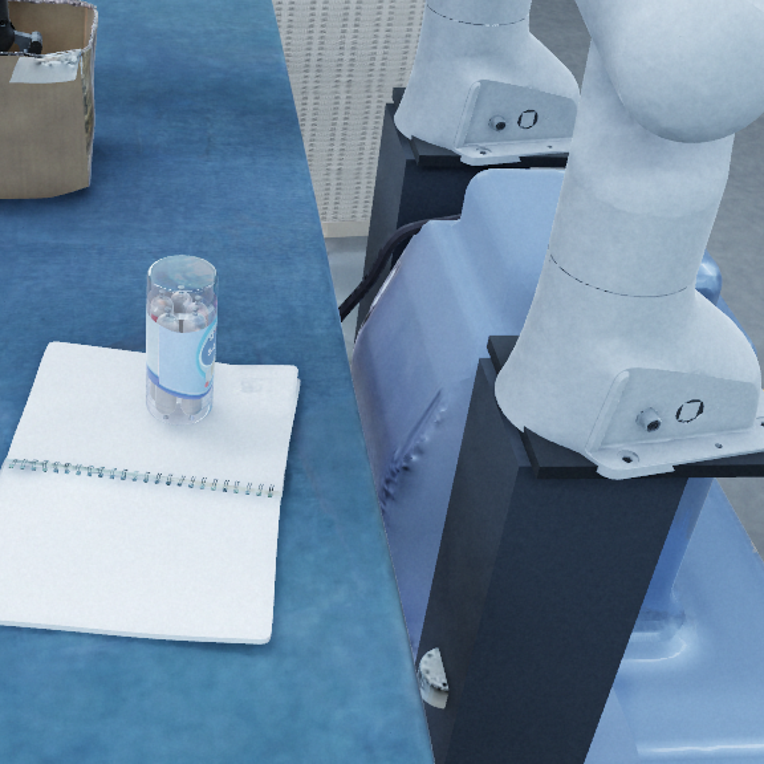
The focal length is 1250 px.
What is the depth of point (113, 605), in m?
0.827
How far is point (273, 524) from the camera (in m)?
0.895
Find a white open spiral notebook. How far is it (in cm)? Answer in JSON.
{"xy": [108, 549], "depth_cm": 86.4}
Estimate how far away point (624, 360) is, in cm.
91.6
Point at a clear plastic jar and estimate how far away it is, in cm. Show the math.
Pixel: (174, 362)
Edge pixels: (146, 362), (214, 362)
Size in the image = 214 - 146 = 68 px
True size ~ 5.2 cm
Depth = focal length * true size / size in the image = 1250 * 5.2 / 68 = 95.6 cm
